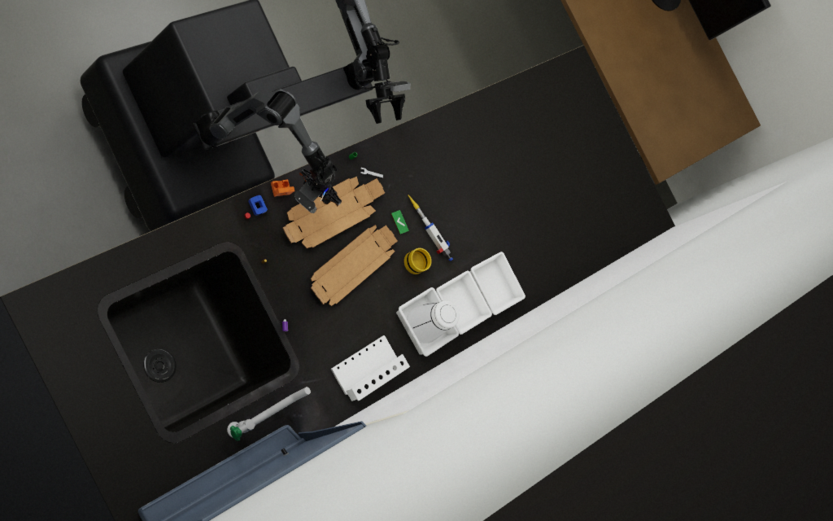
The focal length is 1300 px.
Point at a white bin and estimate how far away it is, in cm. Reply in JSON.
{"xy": [454, 292], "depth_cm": 459.9}
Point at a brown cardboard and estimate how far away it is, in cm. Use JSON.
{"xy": [352, 260], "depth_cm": 441.3}
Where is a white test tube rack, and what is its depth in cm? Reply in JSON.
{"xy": [364, 360], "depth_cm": 433.0}
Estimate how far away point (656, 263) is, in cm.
424.0
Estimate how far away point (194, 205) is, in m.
4.77
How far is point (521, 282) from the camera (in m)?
4.77
